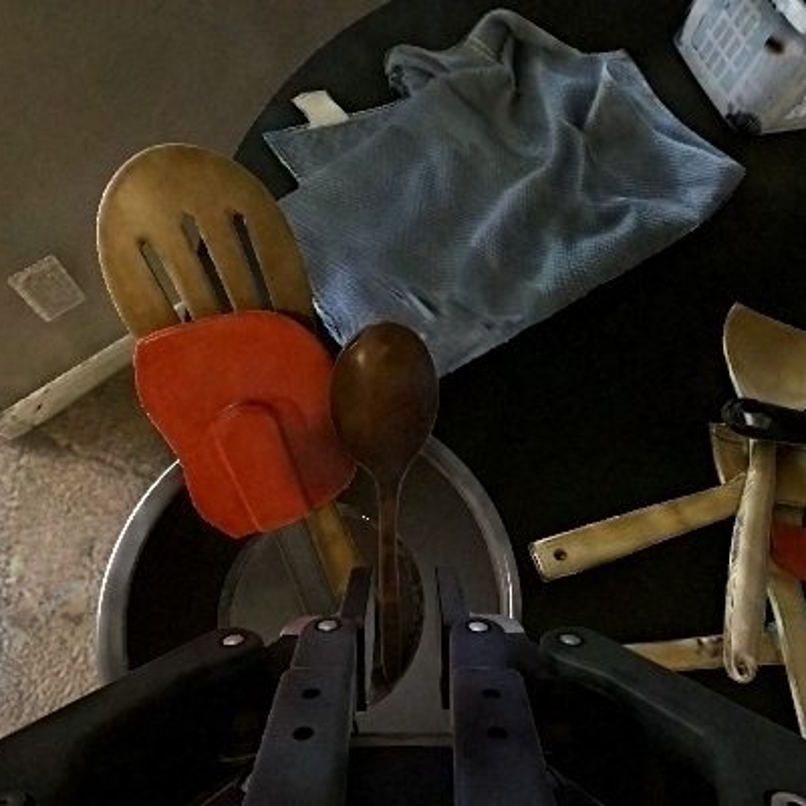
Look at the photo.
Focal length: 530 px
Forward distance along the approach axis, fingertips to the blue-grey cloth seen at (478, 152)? 326 mm
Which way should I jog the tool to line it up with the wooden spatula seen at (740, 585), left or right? right
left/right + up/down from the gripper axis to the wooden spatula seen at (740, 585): 210 mm right, then 65 mm down
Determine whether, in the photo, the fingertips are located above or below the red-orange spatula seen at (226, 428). below
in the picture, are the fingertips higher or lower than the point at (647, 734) higher
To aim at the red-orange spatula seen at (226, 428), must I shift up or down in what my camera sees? up
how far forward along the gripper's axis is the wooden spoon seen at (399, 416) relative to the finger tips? 35 mm
